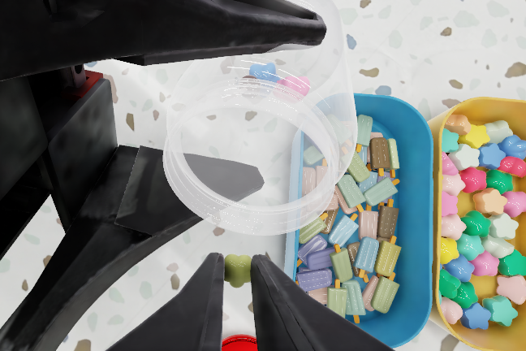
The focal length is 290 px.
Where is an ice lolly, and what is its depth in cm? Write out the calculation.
Position in the image: (366, 257)
Opposite edges: (360, 276), (371, 238)
Apparent size = sqrt((371 - 360)^2 + (276 - 238)^2) = 40 px
Actual size ≈ 3.4 cm
Distance from the camera = focal length * actual size / apparent size = 290 * 3.4 / 40 = 24.6 cm
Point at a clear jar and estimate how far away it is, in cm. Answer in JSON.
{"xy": [288, 100], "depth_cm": 8.2}
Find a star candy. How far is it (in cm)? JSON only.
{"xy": [468, 297], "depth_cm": 23.9}
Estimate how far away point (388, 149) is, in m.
0.259
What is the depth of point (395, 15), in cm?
28.6
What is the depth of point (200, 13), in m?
0.066
